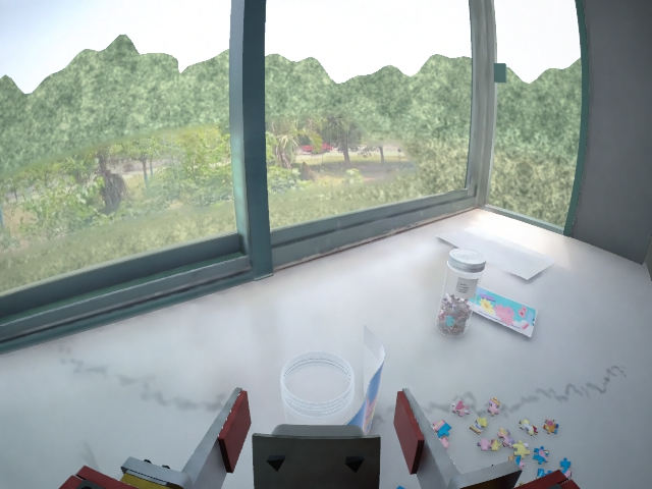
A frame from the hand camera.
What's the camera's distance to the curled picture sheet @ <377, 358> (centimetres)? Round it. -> 26
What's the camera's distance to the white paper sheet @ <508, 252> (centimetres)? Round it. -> 67
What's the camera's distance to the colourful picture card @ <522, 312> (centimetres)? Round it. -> 43
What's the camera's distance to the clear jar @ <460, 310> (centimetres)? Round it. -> 37
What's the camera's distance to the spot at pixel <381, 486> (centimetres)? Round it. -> 20
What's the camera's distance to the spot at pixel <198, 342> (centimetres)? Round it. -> 38
